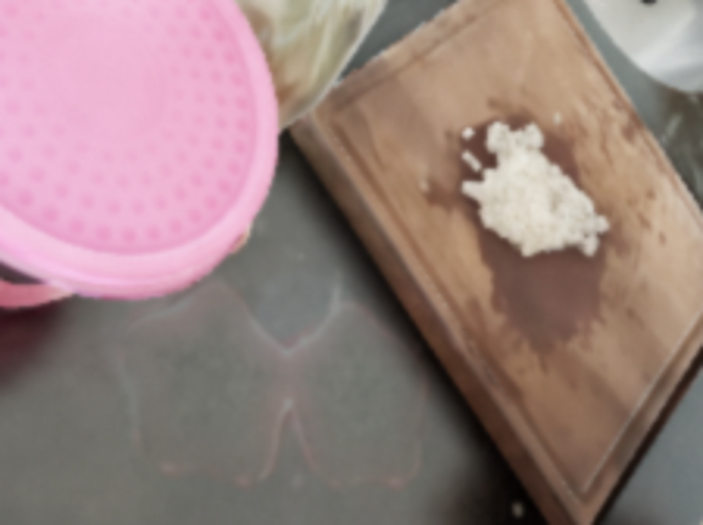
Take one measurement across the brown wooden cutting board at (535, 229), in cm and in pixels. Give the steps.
Physical size: about 23.8 cm
Edges: (406, 35), (659, 414)
Apparent size = sqrt((659 - 406)^2 + (414 - 35)^2) = 456 px
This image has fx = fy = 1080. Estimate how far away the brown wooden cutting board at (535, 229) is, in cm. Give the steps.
Depth = focal length * physical size / apparent size = 1080 * 23.8 / 456 = 56.4 cm
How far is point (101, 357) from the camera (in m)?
0.408
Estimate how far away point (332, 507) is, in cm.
44.6
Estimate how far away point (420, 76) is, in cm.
54.8
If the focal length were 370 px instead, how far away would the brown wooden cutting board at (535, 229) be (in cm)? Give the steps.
Depth = focal length * physical size / apparent size = 370 * 23.8 / 456 = 19.3 cm
